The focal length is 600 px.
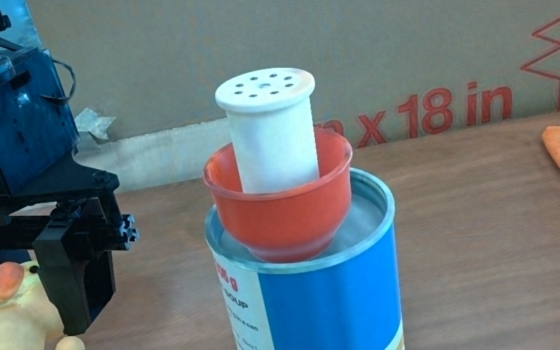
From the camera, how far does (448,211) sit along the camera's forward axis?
327 millimetres

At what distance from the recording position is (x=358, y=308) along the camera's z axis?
0.186 metres

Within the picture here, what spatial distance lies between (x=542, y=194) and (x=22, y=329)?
10.42 inches

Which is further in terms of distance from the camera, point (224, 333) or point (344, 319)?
point (224, 333)

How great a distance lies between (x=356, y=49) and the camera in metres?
0.385

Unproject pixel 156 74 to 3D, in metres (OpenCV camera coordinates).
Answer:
(-0.079, -0.064, 0.381)

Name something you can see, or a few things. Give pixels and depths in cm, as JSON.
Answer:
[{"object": "white cylinder", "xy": [259, 114], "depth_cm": 16.4}]

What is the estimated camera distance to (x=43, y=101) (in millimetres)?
235

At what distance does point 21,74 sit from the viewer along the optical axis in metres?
0.221

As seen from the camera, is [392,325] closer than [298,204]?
No

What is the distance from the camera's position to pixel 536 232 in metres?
0.297

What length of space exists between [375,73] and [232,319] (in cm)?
23.5

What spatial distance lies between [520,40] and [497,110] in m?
0.049

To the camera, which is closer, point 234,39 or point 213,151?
point 234,39

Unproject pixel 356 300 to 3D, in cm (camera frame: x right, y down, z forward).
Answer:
(2.4, 3.9, 18.5)

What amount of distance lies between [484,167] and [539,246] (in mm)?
84

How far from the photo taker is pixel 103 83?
1.251 feet

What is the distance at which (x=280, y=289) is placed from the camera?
0.179 meters
